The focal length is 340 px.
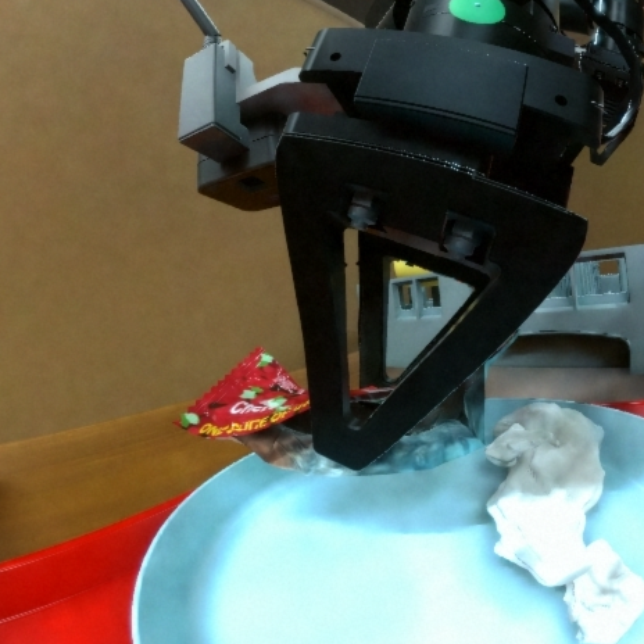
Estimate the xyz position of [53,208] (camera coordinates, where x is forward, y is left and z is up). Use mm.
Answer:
(265, 279, 118)

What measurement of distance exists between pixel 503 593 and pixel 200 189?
0.17 meters

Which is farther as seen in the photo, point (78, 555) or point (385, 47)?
point (78, 555)

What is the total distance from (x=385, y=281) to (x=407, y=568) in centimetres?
10.5

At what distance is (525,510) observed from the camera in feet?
0.26

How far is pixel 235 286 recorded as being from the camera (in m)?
0.41

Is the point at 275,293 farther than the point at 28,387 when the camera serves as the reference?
Yes

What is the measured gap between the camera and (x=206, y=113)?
0.09 meters

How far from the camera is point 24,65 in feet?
0.69

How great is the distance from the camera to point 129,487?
16.2 cm

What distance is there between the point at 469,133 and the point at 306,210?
0.04 metres

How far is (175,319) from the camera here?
35.9cm

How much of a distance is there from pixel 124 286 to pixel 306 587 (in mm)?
337

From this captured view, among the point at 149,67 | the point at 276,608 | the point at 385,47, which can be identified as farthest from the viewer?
the point at 149,67

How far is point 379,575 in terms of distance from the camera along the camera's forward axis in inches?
3.28

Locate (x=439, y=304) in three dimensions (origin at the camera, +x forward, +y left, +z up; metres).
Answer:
(0.461, -0.165, 0.024)

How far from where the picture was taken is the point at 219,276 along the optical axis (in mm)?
397
